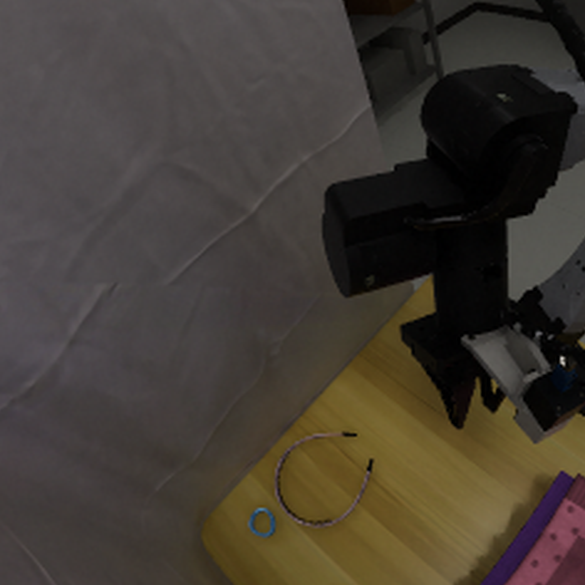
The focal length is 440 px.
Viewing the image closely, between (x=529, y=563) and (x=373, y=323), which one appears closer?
(x=529, y=563)

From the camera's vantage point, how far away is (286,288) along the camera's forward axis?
50.4 centimetres

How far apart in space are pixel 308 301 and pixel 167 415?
0.712ft

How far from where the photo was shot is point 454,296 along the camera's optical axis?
11.44 inches

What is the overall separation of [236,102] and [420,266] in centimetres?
20.8

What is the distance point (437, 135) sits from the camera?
24.3cm

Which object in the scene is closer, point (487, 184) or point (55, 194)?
point (487, 184)

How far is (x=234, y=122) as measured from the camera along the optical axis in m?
0.356

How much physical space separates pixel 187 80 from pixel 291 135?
0.127 metres

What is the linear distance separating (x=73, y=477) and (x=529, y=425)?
397 millimetres

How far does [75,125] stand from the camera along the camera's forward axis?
267 mm

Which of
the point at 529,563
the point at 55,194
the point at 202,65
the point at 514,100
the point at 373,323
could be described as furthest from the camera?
the point at 373,323

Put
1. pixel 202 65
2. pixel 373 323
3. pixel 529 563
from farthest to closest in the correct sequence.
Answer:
pixel 373 323
pixel 529 563
pixel 202 65

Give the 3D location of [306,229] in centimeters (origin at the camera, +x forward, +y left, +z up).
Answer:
(47.9, -1.4, 6.9)

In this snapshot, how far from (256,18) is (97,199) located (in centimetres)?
18.5

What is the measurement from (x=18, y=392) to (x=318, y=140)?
351 mm

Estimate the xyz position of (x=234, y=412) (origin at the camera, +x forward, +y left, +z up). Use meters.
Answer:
(0.543, 0.076, -0.150)

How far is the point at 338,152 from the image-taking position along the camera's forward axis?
1.435 ft

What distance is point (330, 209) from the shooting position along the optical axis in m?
0.258

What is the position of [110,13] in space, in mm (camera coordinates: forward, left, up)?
(233, 124, 179)

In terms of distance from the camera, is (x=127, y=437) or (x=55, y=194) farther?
(x=127, y=437)

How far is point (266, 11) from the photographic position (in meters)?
0.309

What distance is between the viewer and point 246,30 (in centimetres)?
31.6
